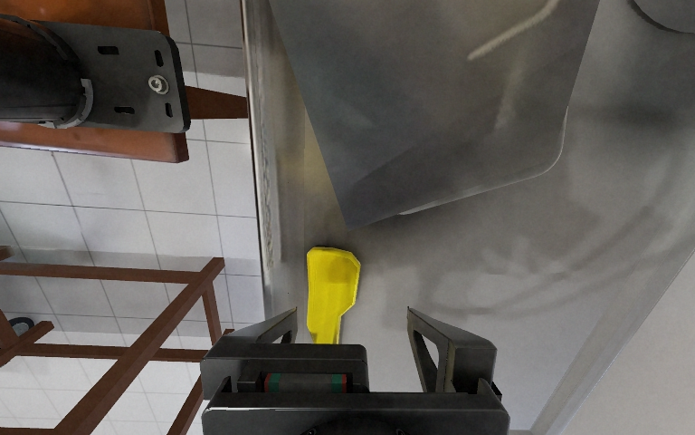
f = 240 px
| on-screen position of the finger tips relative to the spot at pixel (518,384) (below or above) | above |
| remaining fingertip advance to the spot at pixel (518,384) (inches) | 4 |
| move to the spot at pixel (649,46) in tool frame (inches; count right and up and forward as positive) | +8, +7, +1 |
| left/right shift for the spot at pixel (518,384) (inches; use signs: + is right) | +8 |
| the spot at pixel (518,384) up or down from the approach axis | down |
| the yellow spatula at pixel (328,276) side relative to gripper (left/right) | left |
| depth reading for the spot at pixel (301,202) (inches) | 8 |
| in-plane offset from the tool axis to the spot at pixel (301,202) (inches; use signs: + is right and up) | -2, +3 |
